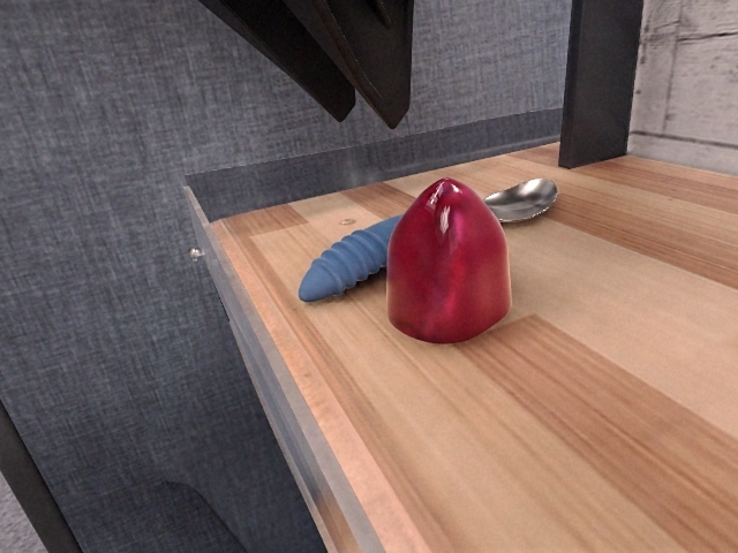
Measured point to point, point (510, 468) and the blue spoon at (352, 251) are 97mm apart.
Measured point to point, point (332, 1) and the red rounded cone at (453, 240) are 95mm apart.
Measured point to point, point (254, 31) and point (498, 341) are 155mm apart.
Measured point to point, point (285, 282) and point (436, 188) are 82mm apart.
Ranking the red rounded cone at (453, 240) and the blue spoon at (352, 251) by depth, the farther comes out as the blue spoon.
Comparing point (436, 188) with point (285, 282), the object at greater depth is point (285, 282).
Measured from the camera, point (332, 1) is 171mm away.
